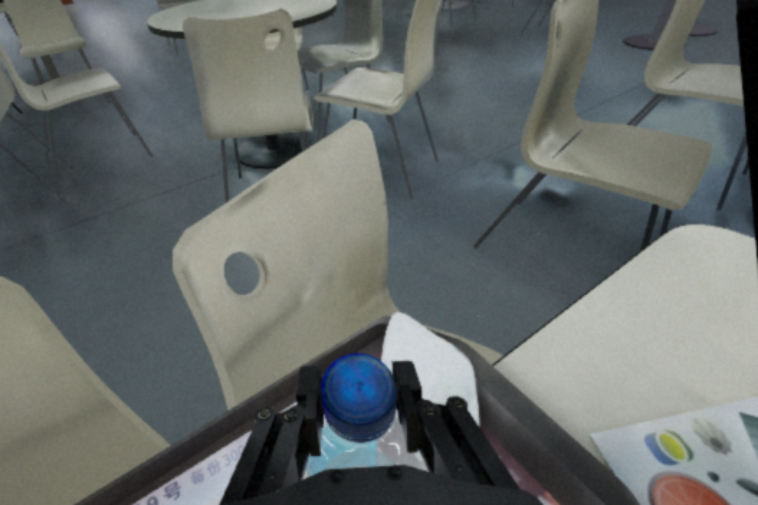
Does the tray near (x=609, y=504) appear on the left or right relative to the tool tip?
right
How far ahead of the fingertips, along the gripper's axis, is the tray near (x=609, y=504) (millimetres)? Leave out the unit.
60
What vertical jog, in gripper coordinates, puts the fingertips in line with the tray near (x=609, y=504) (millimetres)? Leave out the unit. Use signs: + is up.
-162
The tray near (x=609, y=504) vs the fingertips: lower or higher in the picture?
lower
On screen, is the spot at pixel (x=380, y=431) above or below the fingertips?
below
